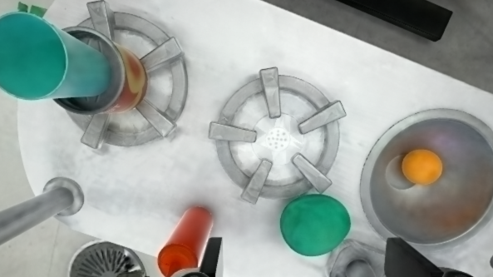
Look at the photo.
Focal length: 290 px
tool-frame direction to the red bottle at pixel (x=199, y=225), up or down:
Down
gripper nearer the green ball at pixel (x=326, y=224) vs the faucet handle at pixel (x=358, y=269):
The green ball
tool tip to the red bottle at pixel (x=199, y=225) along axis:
11.6 centimetres
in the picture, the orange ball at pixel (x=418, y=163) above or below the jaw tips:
Above
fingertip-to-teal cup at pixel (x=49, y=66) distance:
21.8 centimetres
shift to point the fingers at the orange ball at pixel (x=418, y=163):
Right by 17.5 centimetres, then up by 1.3 centimetres
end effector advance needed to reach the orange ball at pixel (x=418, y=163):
18.5 centimetres
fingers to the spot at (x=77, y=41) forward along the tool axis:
4.7 centimetres
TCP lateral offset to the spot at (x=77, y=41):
Left by 14.1 centimetres
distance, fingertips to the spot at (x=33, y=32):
21.2 centimetres
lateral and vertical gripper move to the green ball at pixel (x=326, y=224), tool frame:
Right by 4.3 centimetres, then down by 2.9 centimetres
